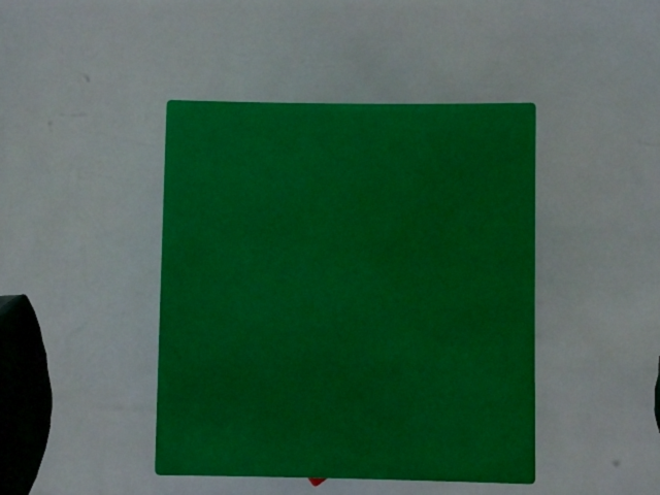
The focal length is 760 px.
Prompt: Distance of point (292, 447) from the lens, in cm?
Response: Approximately 9.8 cm

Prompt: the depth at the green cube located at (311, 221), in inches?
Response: Approximately 3.9 in

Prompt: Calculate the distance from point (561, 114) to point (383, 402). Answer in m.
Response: Approximately 0.178 m

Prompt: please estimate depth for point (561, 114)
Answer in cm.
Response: Approximately 25.0 cm

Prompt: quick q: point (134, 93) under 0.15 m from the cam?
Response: No

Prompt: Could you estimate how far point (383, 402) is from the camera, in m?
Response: Approximately 0.098 m

